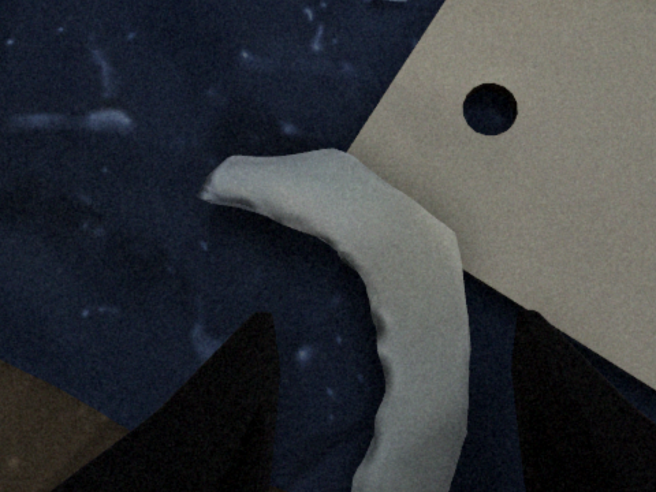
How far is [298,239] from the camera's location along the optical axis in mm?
140

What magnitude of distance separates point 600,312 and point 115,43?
114mm

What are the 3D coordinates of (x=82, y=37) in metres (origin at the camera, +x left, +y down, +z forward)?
(0.053, -0.045, 0.149)

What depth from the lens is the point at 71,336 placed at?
14.3 centimetres

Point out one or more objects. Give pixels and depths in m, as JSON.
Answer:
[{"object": "long curved strip", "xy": [428, 299], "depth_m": 0.120}]

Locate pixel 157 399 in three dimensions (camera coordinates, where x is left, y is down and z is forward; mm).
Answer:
(34, 30, 140)

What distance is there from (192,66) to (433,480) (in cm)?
9.5

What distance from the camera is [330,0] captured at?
14.4 cm

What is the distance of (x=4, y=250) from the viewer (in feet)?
0.479

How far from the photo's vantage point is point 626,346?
0.413 feet

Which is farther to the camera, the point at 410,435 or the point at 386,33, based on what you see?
the point at 386,33

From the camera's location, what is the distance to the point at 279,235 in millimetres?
140

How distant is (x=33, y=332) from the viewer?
0.472 feet

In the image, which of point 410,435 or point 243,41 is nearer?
point 410,435

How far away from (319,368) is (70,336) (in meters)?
0.051

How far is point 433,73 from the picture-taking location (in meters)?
0.135
